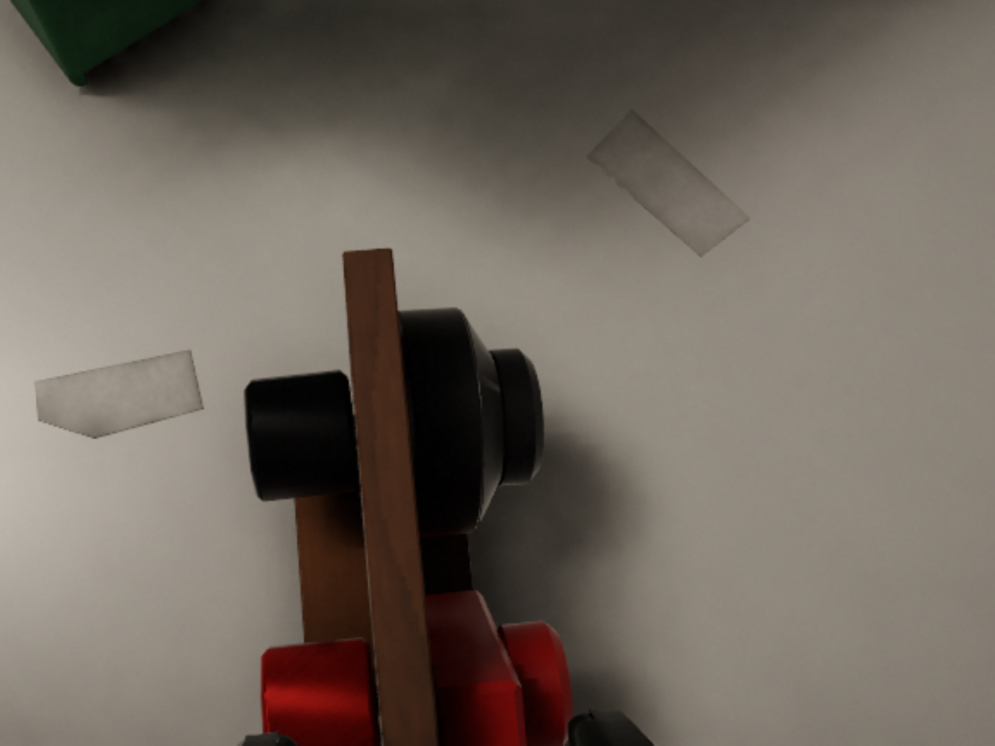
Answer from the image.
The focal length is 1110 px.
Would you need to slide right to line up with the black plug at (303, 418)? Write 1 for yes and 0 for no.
0
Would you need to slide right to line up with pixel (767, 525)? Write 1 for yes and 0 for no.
1
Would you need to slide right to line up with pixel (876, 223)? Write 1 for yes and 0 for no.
1
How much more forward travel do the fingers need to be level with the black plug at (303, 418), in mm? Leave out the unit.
46
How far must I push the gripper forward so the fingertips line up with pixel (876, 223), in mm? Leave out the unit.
108
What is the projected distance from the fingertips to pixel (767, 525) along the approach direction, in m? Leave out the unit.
0.081
